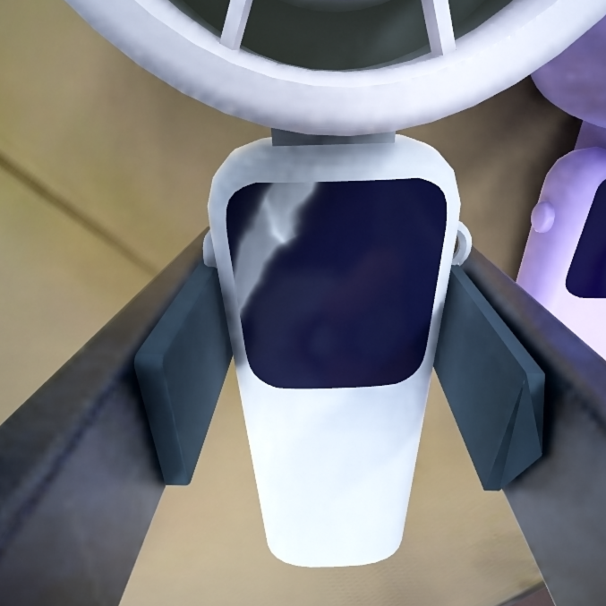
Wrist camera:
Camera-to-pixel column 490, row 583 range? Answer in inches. 8.5 in
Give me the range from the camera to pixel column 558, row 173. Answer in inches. 3.9 in
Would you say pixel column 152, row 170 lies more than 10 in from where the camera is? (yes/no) No
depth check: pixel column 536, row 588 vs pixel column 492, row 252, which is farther Pixel column 536, row 588
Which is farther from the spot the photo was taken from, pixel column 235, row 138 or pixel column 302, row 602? Pixel column 302, row 602
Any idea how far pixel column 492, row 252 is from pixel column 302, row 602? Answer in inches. 9.0 in
